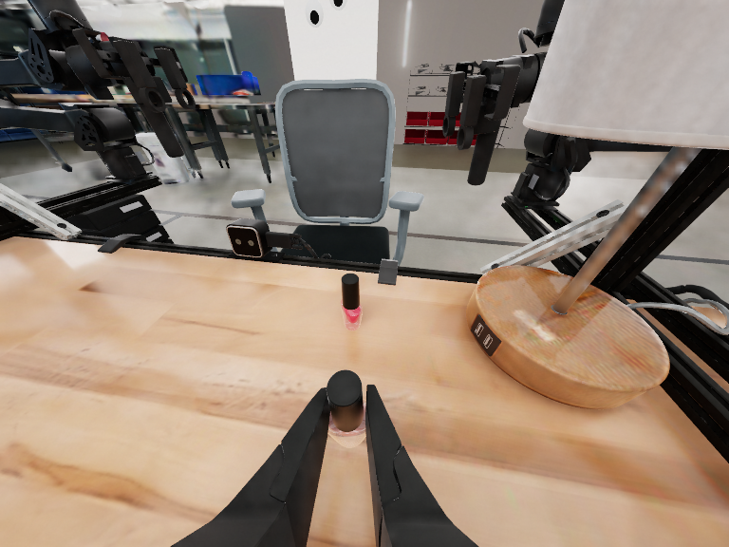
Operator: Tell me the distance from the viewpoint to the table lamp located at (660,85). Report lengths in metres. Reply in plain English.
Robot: In this image, the depth of the table lamp located at (660,85) is roughly 0.073 meters.
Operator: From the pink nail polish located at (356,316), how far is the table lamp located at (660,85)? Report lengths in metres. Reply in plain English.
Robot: The direct distance between the pink nail polish located at (356,316) and the table lamp located at (660,85) works out to 0.191 meters.
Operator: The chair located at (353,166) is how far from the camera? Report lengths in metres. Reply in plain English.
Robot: The image puts the chair located at (353,166) at a depth of 0.971 meters.
